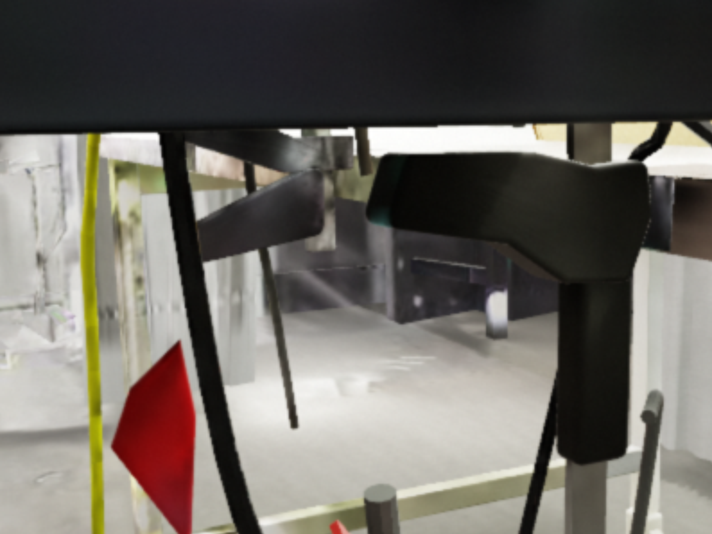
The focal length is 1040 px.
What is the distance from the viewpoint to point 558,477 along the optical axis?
167.3cm

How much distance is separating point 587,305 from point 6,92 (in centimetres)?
24.2

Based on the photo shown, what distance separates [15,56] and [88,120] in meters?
0.012

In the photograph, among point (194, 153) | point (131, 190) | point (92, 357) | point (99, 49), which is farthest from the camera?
point (131, 190)

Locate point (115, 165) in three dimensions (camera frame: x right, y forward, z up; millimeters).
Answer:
(-303, 1316, 128)

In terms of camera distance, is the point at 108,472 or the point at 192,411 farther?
the point at 108,472

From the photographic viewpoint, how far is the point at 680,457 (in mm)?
2317

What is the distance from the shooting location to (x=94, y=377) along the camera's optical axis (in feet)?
2.644

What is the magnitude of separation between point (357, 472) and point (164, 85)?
219.4cm

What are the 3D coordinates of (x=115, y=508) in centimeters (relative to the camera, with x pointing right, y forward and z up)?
(-49.0, 211.5, -49.2)

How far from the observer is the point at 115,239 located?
1.350 meters

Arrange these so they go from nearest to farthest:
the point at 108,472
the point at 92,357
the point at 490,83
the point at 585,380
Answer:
the point at 490,83, the point at 585,380, the point at 92,357, the point at 108,472

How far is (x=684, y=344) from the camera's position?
2.118 m

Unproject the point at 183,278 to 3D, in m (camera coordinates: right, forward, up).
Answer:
(-0.047, 0.287, -0.003)

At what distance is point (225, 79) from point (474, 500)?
5.016 ft

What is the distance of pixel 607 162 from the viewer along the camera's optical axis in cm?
34.4

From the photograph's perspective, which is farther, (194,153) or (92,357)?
(194,153)

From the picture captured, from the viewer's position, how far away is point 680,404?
2133 mm

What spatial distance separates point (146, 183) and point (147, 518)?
0.448 metres

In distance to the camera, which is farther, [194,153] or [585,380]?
[194,153]

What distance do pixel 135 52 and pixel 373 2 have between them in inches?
1.41

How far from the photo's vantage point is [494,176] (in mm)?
319

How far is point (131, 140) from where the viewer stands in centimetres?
114.5
